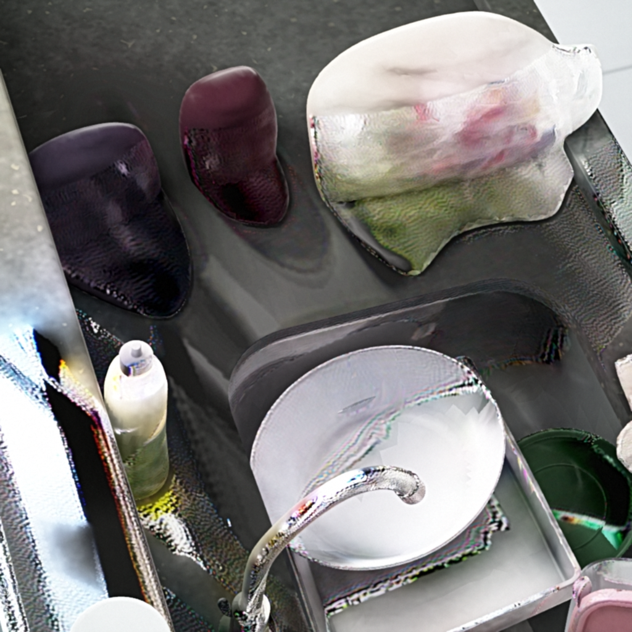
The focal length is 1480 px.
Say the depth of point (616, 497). 4.1 ft.
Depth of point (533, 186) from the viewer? 4.5 ft.
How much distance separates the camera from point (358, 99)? 4.3 ft.
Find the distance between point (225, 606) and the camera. 3.5 ft.
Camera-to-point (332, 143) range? 4.3 ft.
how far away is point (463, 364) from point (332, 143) 0.8 ft.
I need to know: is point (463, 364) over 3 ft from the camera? Yes.
